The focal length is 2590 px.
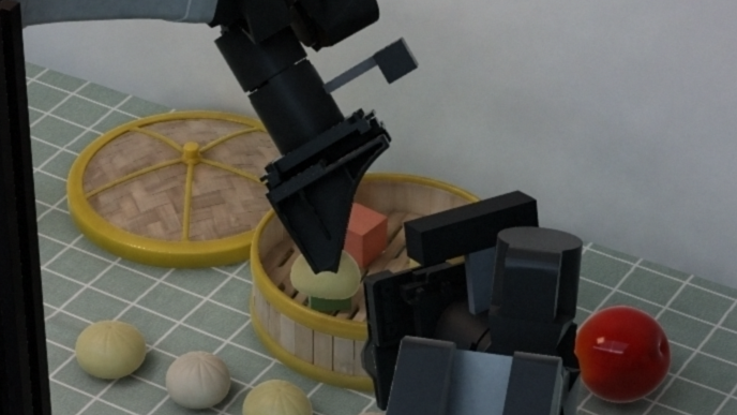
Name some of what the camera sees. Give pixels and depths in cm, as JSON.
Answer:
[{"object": "white bun", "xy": [207, 376], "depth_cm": 203.4}, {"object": "red apple", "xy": [641, 357], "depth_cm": 201.4}, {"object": "yellow bun", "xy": [330, 287], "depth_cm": 198.2}]

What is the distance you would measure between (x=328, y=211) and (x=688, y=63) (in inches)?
13.21

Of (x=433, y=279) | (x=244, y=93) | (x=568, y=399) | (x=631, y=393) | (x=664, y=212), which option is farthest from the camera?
(x=244, y=93)

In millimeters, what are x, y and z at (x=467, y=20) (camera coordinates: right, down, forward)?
(84, -157, 2185)

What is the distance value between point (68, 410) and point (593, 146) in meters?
0.497

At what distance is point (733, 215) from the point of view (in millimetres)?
2151

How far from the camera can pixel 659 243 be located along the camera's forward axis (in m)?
2.205

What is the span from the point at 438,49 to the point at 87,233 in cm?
34.1

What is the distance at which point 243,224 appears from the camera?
2.222 m

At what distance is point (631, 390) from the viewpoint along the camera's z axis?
6.651 ft

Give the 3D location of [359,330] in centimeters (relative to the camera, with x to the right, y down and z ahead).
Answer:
(-0.7, 9.7, 203.7)

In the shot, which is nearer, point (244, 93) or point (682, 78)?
point (682, 78)

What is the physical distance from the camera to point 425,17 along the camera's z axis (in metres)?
2.205

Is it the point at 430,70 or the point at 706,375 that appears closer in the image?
the point at 706,375

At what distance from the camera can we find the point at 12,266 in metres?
1.545

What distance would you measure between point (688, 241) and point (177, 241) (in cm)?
43.3

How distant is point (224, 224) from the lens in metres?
2.218

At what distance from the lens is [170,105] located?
2.407 metres
